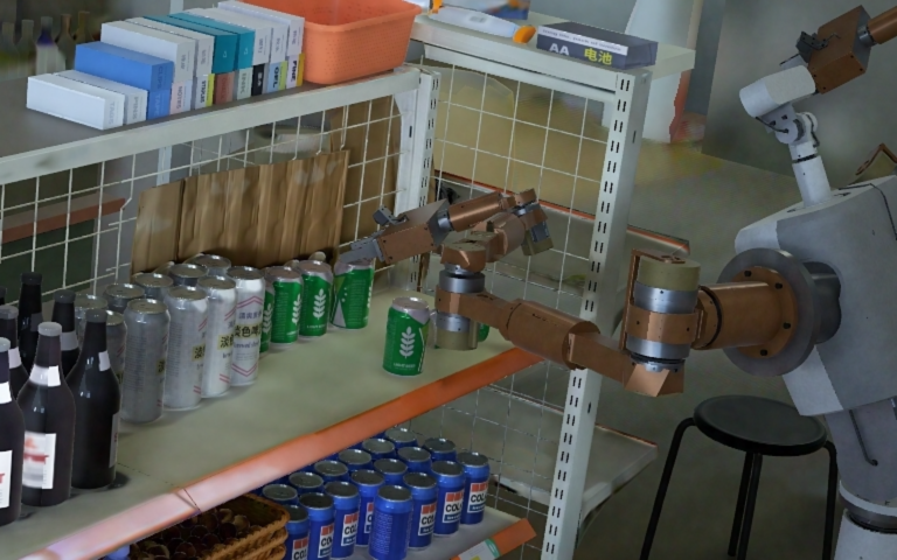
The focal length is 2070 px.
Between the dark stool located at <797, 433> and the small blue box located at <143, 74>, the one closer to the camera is the small blue box.
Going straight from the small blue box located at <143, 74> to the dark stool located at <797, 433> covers 7 ft.
